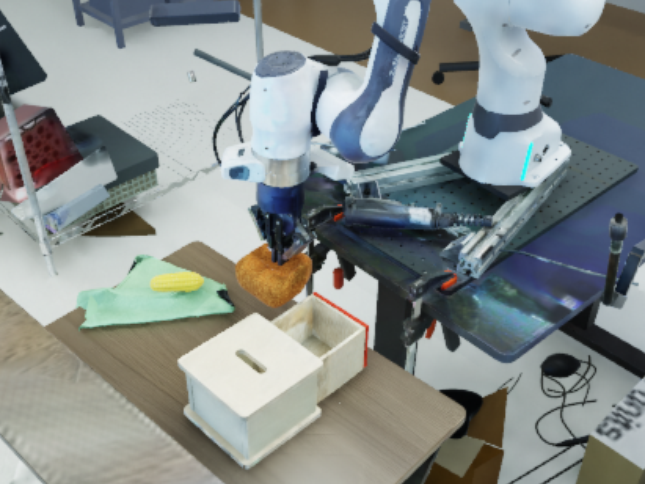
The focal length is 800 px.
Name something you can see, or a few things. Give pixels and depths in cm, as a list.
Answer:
- yellow toy corn (176, 282): 137.4 cm
- wooden box (240, 387): 108.2 cm
- green cloth (135, 286): 141.7 cm

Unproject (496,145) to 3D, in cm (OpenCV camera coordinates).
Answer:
(31.2, -17.3, 146.2)

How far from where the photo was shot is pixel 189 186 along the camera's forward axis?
2.98 meters

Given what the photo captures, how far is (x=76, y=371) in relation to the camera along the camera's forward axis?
107.8cm

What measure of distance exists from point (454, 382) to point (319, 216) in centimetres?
92.0

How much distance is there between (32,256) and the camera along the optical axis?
8.641 feet

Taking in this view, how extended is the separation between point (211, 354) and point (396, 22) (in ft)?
1.69

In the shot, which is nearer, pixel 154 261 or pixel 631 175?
pixel 154 261

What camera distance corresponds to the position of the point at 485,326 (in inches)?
50.51

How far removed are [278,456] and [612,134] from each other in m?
1.11

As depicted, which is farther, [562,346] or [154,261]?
[562,346]

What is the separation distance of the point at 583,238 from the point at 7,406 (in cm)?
102.0

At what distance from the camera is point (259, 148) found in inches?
45.08

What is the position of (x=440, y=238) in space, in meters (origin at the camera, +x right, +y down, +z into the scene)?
(0.211, -0.006, 1.454)

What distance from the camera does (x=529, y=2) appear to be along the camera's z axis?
128.6cm

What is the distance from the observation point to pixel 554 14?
1278mm

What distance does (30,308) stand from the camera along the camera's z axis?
2.43 m
